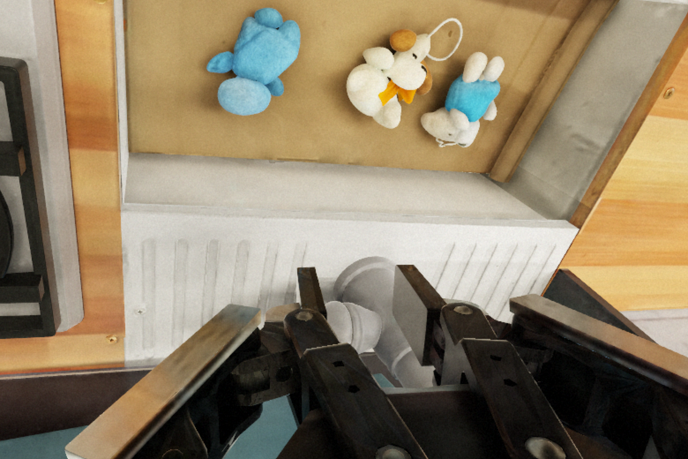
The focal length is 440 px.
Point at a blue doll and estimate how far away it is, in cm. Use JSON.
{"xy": [267, 56], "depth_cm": 27.3}
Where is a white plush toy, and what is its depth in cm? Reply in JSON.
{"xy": [413, 49], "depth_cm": 29.6}
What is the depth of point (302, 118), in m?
0.332
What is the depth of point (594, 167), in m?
0.325
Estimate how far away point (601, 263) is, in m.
0.364
